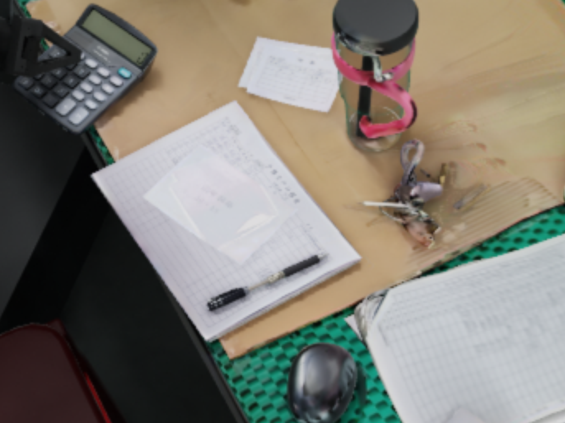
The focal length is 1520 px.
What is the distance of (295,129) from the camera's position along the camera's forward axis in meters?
1.78

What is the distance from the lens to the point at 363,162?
1752 mm

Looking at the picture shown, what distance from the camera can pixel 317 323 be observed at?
5.370 feet

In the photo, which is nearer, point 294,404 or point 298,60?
point 294,404

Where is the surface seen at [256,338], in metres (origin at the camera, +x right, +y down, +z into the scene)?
(-0.028, 0.135, 1.622)

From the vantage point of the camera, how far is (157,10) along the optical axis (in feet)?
6.26

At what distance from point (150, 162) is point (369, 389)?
383 mm

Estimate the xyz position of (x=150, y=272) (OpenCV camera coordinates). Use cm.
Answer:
(-22.4, 10.4, 260.1)

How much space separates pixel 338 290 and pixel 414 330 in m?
0.10

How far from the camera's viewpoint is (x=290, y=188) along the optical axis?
1727 millimetres

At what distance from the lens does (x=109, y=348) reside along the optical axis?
251.8 cm

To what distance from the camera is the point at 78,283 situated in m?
2.60

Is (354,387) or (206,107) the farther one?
(206,107)

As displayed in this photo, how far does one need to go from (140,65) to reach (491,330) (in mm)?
537

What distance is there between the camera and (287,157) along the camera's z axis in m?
1.76

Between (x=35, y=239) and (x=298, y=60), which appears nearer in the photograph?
(x=298, y=60)

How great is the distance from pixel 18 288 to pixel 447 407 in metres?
0.95
